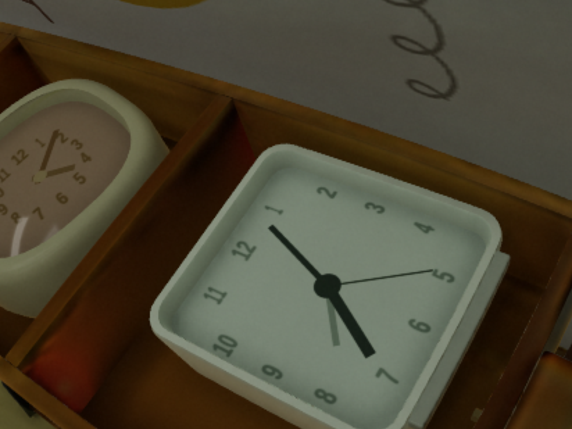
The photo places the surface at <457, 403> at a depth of 21.3 cm.
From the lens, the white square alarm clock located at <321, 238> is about 22.7 cm away.
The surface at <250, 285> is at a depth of 22.2 cm.
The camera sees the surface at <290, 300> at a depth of 21.6 cm.
